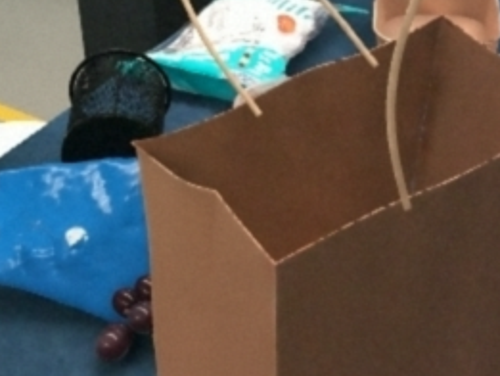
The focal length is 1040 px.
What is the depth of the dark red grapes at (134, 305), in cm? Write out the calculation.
Physical size ~ 6.1 cm
Opposite edges: (115, 362), (145, 274)
Apparent size = sqrt((145 - 115)**2 + (362 - 274)**2) = 93 px
Depth = focal length * physical size / apparent size = 1040 * 6.1 / 93 = 68.2 cm
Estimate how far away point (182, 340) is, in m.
0.53
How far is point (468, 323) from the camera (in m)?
0.53
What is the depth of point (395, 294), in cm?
47.4
